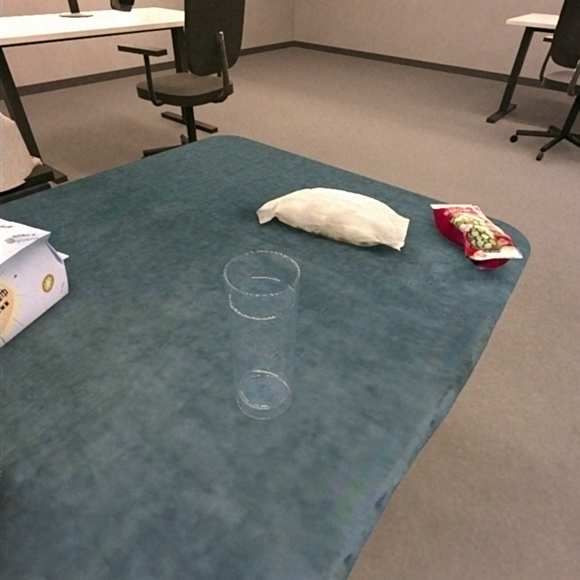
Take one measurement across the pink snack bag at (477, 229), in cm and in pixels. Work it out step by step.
Physical size ≈ 5.1 cm
Opposite edges: (461, 247), (487, 219)
Size in pixels = √((487 - 461)² + (247 - 219)²) = 38 px
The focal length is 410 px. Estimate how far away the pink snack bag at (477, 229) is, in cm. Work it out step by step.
Depth = focal length · physical size / size in pixels = 410 · 5.1 / 38 = 55.0 cm
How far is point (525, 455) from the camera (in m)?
1.16
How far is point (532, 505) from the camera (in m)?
1.05
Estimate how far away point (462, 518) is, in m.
1.02
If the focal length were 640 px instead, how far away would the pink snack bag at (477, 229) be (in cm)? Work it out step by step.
Depth = focal length · physical size / size in pixels = 640 · 5.1 / 38 = 85.9 cm
